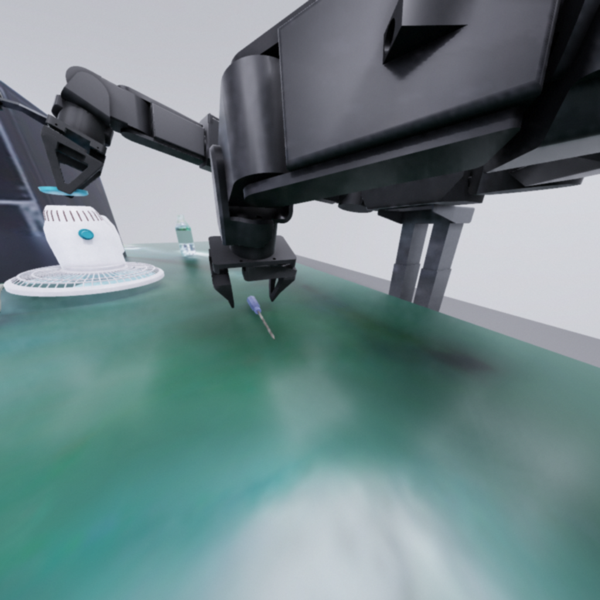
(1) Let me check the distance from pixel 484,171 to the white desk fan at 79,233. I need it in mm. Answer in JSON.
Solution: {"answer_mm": 558}
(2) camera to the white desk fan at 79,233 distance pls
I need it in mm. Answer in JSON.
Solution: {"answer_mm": 336}
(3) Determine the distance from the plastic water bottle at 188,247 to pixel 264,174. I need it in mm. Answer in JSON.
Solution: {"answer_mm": 907}
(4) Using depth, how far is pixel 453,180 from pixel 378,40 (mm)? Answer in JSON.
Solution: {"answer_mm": 409}
